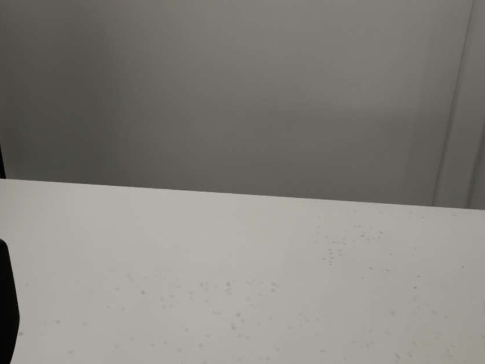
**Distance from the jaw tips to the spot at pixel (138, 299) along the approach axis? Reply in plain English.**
Along where the gripper points, the separation between its tips and the spot at pixel (138, 299) is 13.3 inches.

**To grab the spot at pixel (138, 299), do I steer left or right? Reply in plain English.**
Compared with the jaws, the spot at pixel (138, 299) is off to the left.

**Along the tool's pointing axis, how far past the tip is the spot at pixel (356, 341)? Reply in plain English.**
The forward distance from the fingertips along the tool axis to the spot at pixel (356, 341) is 11.5 inches.

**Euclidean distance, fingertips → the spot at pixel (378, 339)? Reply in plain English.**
Straight-line range from the fingertips to the spot at pixel (378, 339): 16.3 inches.

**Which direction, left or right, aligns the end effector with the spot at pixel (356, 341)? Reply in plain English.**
The spot at pixel (356, 341) is positioned to the gripper's right.

